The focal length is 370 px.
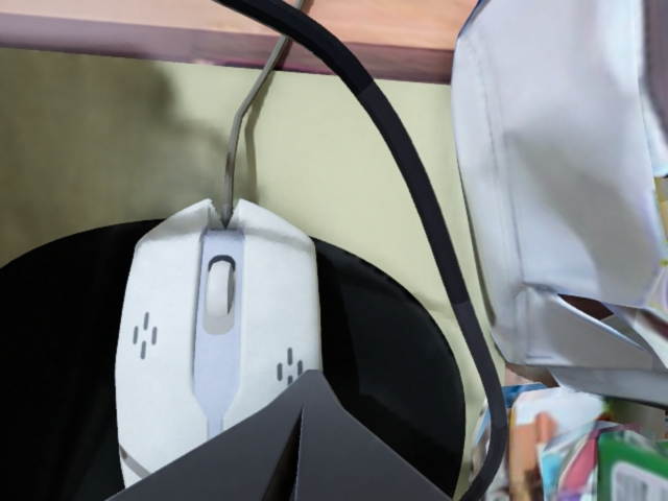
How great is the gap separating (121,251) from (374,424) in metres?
0.110

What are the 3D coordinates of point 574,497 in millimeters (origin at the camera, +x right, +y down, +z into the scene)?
(82, 84, 127)

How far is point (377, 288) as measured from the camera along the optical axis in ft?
0.454

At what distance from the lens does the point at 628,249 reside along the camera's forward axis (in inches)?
2.70

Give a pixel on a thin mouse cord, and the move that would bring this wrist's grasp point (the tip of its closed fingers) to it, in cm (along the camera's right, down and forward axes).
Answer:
(266, 70), offset (-1.8, -10.2, 2.6)

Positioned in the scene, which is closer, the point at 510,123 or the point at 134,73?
the point at 510,123

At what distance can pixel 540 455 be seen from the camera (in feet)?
0.434

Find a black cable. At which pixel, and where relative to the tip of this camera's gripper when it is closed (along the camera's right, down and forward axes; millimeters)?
[340, 56], offset (7, -64, -56)

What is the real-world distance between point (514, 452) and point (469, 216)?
0.277 feet

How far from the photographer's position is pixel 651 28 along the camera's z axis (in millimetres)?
63

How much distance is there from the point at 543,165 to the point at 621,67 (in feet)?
0.076

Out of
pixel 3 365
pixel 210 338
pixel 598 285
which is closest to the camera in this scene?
pixel 598 285

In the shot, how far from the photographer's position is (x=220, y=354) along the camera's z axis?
100 millimetres

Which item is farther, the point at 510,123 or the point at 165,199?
the point at 165,199

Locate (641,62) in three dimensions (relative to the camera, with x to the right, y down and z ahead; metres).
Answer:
(0.054, -0.033, 0.066)

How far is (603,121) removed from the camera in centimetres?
6.4

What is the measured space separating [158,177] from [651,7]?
0.134 m

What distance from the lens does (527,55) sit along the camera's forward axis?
0.273 ft

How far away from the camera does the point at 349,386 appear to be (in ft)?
0.452
